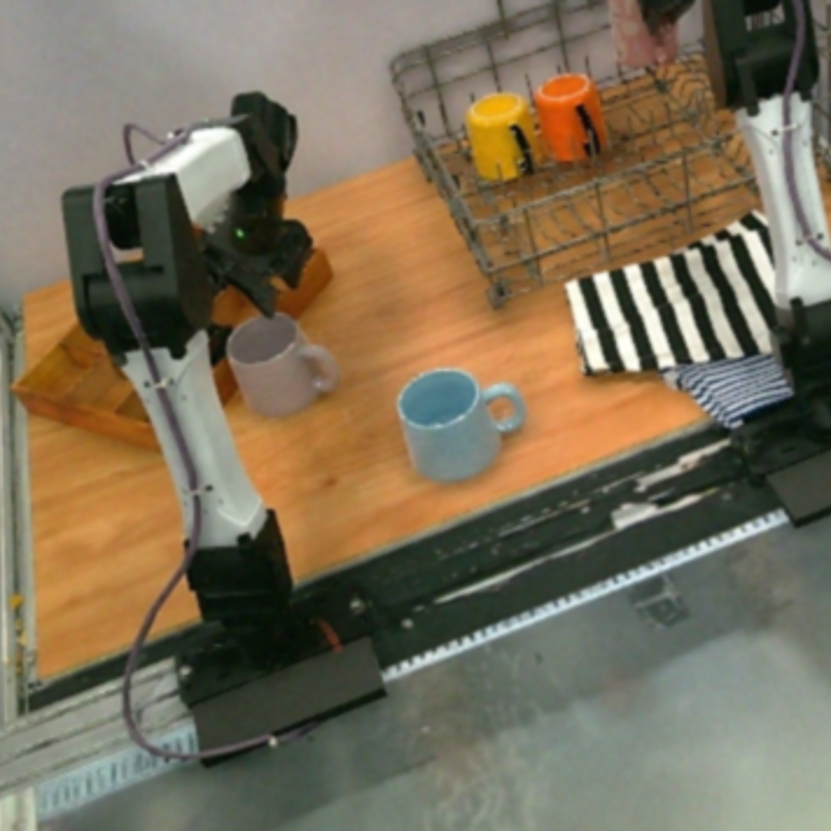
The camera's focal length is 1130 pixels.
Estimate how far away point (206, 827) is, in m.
1.014
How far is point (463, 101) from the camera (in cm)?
166.9
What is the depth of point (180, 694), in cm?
109.0
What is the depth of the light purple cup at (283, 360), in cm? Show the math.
Actual span: about 10.4 cm
Opposite edges: (238, 383), (314, 345)
Span in the image = sqrt((314 - 238)^2 + (383 - 345)^2) = 85 px
Depth = focal length * actual span / span in the image = 1130 * 10.4 / 85 = 138.3 cm
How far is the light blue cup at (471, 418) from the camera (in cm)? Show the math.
Actual span: about 13.6 cm
Opposite edges: (403, 438), (525, 403)
Span in the image = sqrt((525 - 403)^2 + (438 - 403)^2) = 127 px
Depth = focal length * actual span / span in the image = 1130 * 13.6 / 127 = 121.0 cm
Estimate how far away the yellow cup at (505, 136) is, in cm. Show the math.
Actual span: about 8.5 cm
Opposite edges: (471, 145), (534, 129)
Span in the image = sqrt((534 - 471)^2 + (145 - 129)^2) = 65 px
Depth = focal length * actual span / span in the image = 1130 * 8.5 / 65 = 147.8 cm
